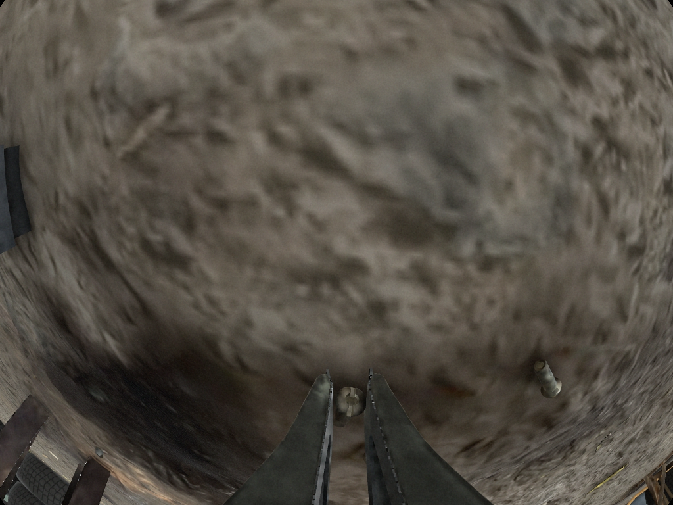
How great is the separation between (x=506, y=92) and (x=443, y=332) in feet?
0.26

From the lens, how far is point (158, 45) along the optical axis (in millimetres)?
61

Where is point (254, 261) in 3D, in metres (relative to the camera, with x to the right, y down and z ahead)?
(-0.025, 0.003, 0.086)

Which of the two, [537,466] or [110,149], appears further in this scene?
[537,466]

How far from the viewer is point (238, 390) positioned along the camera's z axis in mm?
108

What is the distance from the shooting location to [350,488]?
0.497 ft

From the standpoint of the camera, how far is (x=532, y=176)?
0.226 feet

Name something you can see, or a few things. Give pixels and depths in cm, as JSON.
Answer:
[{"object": "small metal fastener", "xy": [348, 401], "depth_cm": 8.2}]

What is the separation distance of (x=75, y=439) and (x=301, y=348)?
0.38 m

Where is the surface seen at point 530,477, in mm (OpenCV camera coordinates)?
(192, 223, 176)

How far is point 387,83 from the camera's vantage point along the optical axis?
6.4cm

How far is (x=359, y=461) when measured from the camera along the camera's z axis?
124mm

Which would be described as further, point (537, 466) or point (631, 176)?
point (537, 466)

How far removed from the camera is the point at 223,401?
11.4 centimetres

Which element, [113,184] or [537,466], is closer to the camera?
[113,184]

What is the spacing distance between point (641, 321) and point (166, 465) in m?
0.37

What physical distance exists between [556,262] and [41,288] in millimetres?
248

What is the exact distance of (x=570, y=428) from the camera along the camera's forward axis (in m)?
0.12
